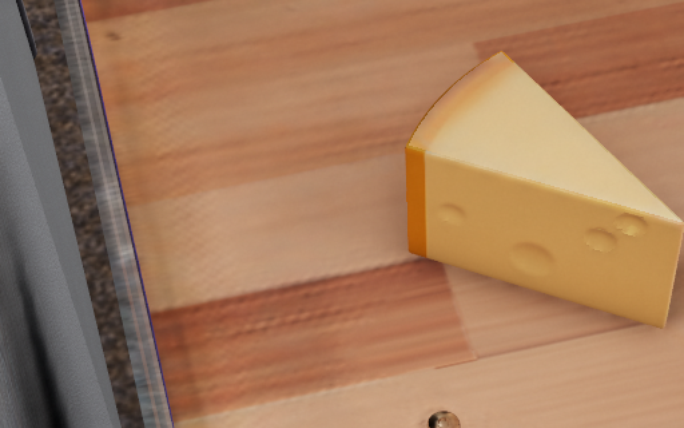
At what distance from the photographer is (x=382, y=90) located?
0.54m

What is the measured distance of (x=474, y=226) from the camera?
1.599ft

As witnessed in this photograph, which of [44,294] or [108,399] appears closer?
[44,294]

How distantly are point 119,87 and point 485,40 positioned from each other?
87mm

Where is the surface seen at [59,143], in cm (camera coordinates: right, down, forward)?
(-15.2, -3.8, 123.6)

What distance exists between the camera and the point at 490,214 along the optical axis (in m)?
0.48

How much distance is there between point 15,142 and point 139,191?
307mm

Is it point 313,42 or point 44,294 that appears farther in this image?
point 44,294

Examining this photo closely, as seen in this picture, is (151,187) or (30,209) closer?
(151,187)

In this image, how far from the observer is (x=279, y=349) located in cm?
48.9

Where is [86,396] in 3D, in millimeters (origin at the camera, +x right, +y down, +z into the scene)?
(-93, 67, 842)

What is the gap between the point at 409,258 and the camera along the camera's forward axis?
504 mm

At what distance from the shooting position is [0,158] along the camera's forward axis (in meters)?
0.70

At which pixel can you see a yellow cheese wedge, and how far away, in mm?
[497,138], 477 mm

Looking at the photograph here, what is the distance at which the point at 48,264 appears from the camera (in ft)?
2.71

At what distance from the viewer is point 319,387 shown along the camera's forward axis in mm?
483

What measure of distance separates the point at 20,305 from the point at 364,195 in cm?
13.4

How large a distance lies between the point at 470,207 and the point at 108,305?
2.293 feet
